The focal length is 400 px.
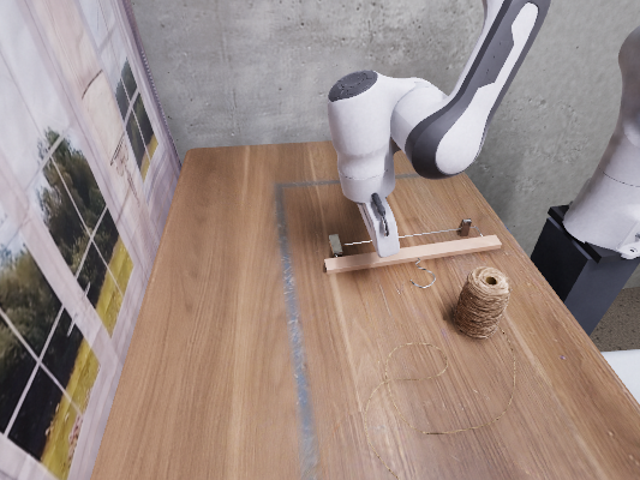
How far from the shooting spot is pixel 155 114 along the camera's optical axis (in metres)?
0.952

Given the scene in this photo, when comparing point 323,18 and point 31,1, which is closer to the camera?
point 31,1

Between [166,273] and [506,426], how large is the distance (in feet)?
2.017

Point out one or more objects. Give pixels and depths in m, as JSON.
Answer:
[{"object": "light brown bar", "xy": [471, 246], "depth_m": 0.768}]

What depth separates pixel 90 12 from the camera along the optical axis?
64.3cm

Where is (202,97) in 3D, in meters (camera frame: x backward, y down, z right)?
(-1.055, -0.369, -0.303)

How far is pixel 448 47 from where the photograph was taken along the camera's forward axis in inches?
40.64

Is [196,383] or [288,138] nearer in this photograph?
[196,383]

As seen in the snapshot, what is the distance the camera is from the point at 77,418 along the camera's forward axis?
19.23 inches

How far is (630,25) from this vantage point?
3.415ft

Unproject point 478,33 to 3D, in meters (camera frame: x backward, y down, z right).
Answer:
(-1.016, -0.540, 0.414)

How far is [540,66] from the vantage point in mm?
1090

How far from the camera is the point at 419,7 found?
96.6cm

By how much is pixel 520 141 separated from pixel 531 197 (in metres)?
0.257

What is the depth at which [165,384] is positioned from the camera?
586mm

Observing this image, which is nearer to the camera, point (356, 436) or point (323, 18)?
point (356, 436)

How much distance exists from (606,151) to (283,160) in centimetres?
73.2

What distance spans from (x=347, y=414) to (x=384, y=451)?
0.067 meters
